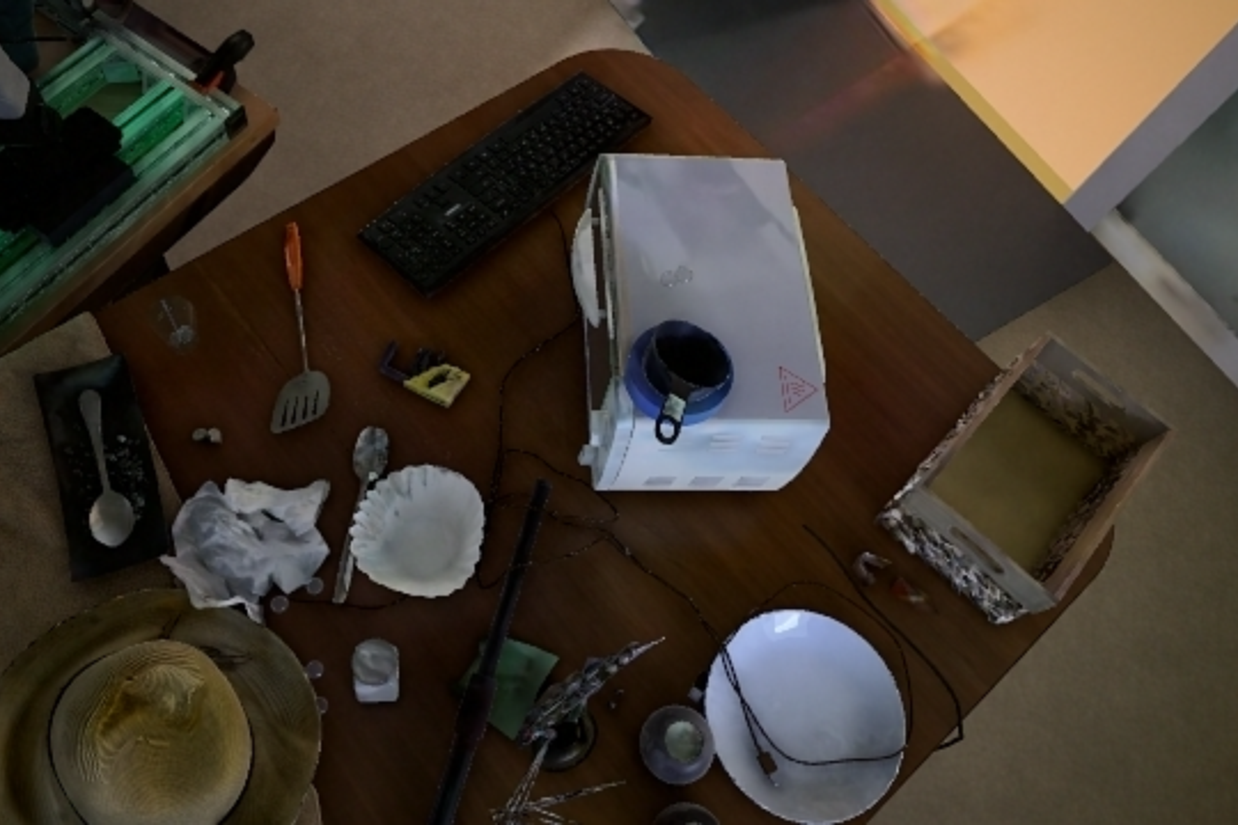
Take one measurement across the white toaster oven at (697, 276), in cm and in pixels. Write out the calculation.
True size ≈ 38.8 cm
Edge pixels: (693, 155), (705, 490)
Size in pixels = √((705 − 693)² + (490 − 155)²) = 335 px
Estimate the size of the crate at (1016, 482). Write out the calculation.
True size ≈ 31.7 cm
Edge pixels: (950, 579), (1116, 382)
Size in pixels = √((1116 − 950)² + (579 − 382)²) = 258 px
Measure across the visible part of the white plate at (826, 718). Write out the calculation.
True size ≈ 21.9 cm
Edge pixels: (706, 717), (903, 717)
Size in pixels = 903 − 706 = 197 px
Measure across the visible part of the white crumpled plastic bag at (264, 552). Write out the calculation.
True size ≈ 16.4 cm
Edge pixels: (176, 552), (330, 552)
Size in pixels = 330 − 176 = 154 px
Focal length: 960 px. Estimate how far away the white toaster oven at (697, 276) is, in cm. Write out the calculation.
Distance = focal length × true size ÷ size in pixels = 960 × 38.8 ÷ 335 = 111.2 cm
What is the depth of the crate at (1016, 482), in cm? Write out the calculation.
Distance = focal length × true size ÷ size in pixels = 960 × 31.7 ÷ 258 = 118.0 cm
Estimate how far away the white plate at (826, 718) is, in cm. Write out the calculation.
Distance = focal length × true size ÷ size in pixels = 960 × 21.9 ÷ 197 = 106.7 cm
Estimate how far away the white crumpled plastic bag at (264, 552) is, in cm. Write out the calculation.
Distance = focal length × true size ÷ size in pixels = 960 × 16.4 ÷ 154 = 102.2 cm
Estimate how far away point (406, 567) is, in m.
1.072
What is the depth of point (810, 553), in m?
1.144
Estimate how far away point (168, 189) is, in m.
1.302
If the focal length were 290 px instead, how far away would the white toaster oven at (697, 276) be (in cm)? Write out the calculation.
Distance = focal length × true size ÷ size in pixels = 290 × 38.8 ÷ 335 = 33.6 cm
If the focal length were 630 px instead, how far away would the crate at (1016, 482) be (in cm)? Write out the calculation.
Distance = focal length × true size ÷ size in pixels = 630 × 31.7 ÷ 258 = 77.4 cm
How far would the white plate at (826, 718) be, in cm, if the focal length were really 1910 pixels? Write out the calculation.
Distance = focal length × true size ÷ size in pixels = 1910 × 21.9 ÷ 197 = 212.3 cm
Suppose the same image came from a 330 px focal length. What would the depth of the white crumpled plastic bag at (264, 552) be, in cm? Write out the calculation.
Distance = focal length × true size ÷ size in pixels = 330 × 16.4 ÷ 154 = 35.1 cm
